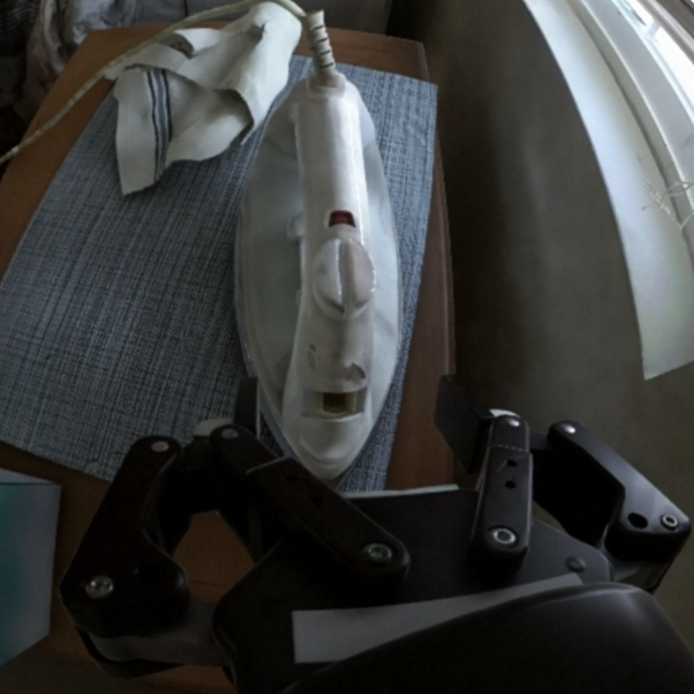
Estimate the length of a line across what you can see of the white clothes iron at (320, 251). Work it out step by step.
True size ≈ 11.1 cm
Opposite edges: (234, 251), (398, 251)
Size in the image = 398 - 234 = 164 px
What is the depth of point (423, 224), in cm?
33.5
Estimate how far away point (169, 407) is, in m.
0.291
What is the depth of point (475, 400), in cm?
14.1
